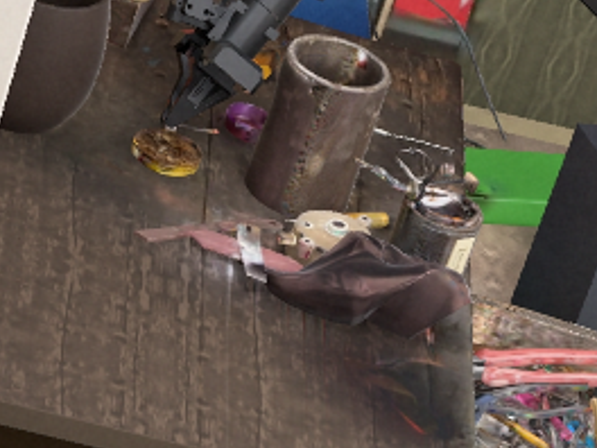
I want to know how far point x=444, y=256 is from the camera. 4.22 meters
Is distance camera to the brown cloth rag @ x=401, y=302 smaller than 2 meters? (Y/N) N
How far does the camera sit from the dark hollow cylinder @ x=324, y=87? 4.21 meters
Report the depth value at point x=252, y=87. 4.23 meters
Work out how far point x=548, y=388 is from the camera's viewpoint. 4.25 meters
